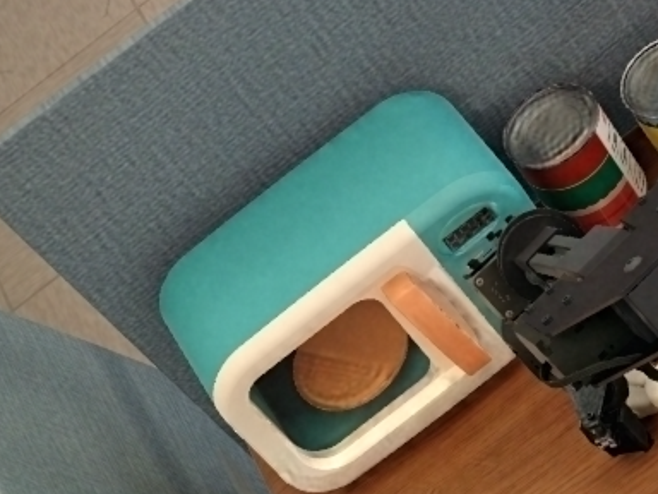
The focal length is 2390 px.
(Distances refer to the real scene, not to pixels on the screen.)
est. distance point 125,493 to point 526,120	1 foot.
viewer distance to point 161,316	5 feet.
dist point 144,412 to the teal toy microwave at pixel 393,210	1 foot.
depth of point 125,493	5 feet.
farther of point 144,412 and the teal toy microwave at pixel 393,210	Point 144,412.
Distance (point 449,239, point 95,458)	1 foot.
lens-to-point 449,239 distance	4 feet.
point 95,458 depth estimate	5 feet.
